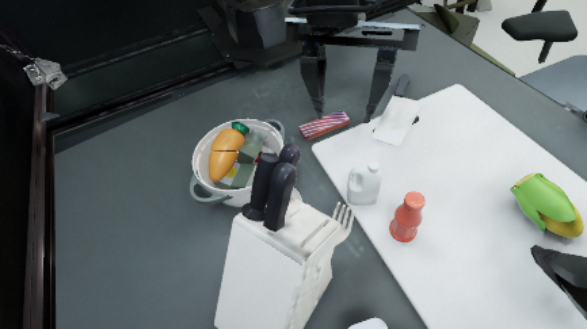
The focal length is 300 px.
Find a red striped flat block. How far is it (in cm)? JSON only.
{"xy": [334, 123], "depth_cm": 46.0}
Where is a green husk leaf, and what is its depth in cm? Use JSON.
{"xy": [548, 202], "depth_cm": 31.9}
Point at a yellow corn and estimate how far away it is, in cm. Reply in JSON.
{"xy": [567, 232], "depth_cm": 32.0}
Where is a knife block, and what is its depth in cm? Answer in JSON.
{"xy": [248, 299], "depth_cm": 25.4}
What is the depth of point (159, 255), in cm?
36.8
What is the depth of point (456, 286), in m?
0.315
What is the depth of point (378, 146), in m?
0.435
